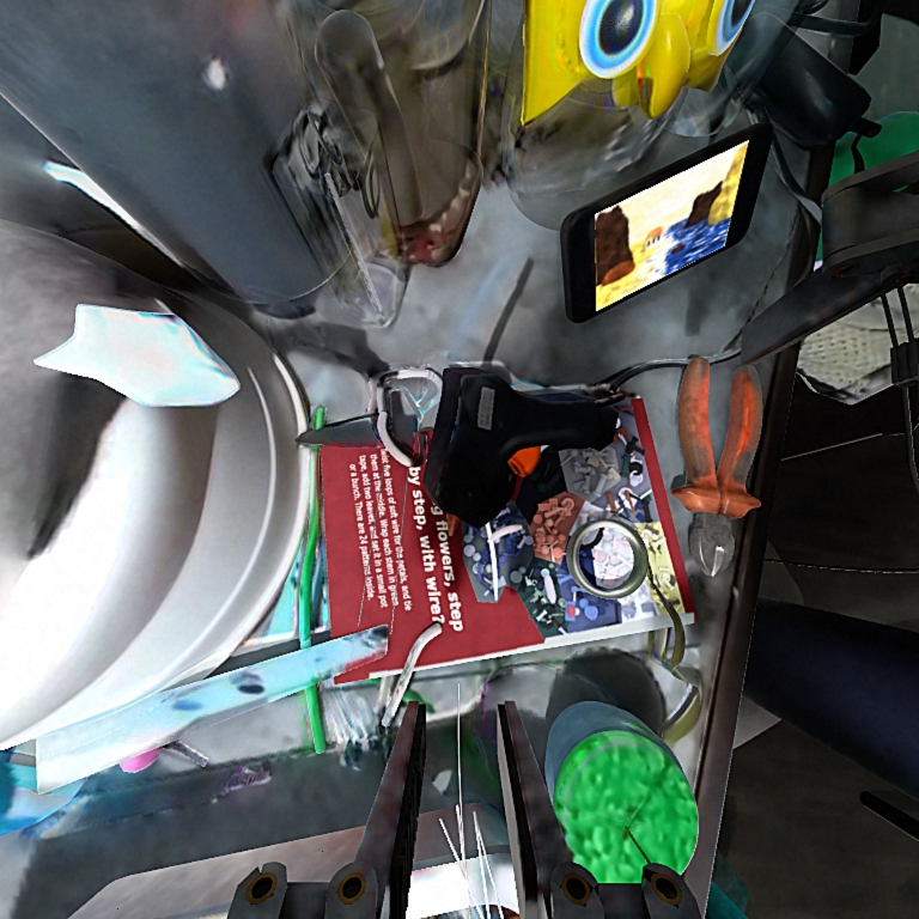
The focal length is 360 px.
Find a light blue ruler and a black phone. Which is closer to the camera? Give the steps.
Light blue ruler: at (64, 768), depth ≈ 21.2 cm
Black phone: at (713, 198), depth ≈ 25.7 cm
Compare the depths: 21.2 < 25.7
Answer: light blue ruler
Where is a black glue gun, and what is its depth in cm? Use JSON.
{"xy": [462, 466], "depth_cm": 23.4}
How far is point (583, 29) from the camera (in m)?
0.164
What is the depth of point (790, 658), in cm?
49.4
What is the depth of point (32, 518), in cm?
14.4
